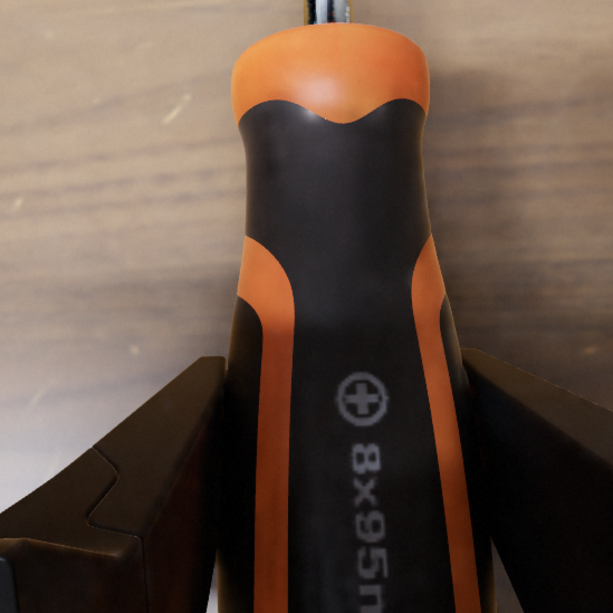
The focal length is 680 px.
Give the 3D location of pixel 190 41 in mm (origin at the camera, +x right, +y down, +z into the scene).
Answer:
(-28, -63, 155)

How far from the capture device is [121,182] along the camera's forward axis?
0.15 meters

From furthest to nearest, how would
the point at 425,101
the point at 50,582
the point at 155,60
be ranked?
the point at 155,60, the point at 425,101, the point at 50,582

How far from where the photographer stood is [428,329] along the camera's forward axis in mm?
91

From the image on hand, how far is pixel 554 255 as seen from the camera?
14.3cm

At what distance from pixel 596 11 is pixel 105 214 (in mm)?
120

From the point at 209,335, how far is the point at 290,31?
74mm

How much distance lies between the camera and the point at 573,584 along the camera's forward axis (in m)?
0.08

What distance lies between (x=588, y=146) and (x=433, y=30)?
43 mm

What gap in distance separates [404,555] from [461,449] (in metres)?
0.01

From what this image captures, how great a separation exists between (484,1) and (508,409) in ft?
0.33

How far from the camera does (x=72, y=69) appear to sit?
158mm

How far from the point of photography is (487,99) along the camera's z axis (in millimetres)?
147

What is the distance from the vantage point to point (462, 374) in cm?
9.7

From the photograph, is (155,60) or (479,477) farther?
(155,60)

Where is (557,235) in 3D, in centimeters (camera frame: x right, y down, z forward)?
(5.2, -1.5, 14.3)

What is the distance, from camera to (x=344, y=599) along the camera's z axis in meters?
0.08

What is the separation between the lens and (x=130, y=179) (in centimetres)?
15.4

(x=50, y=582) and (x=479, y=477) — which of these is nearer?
(x=50, y=582)

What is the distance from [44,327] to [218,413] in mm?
77

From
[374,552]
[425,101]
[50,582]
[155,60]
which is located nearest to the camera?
[50,582]

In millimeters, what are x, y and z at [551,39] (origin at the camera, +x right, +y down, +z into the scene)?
(55, -59, 146)
